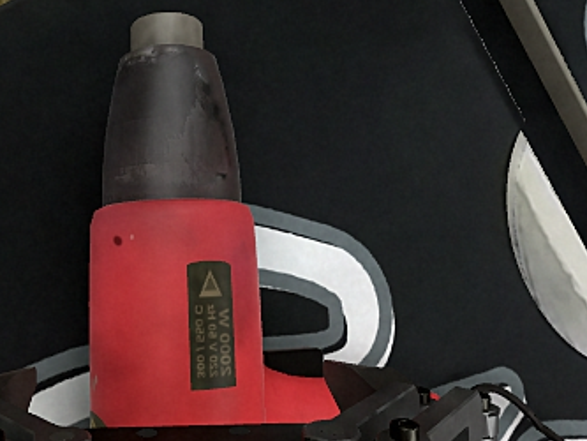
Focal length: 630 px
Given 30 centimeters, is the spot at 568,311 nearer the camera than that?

No.

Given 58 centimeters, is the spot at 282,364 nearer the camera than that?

Yes.

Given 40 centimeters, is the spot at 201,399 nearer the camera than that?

Yes.

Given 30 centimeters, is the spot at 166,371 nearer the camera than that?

Yes.

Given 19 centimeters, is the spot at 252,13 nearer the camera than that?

No.

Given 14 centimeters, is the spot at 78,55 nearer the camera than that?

No.

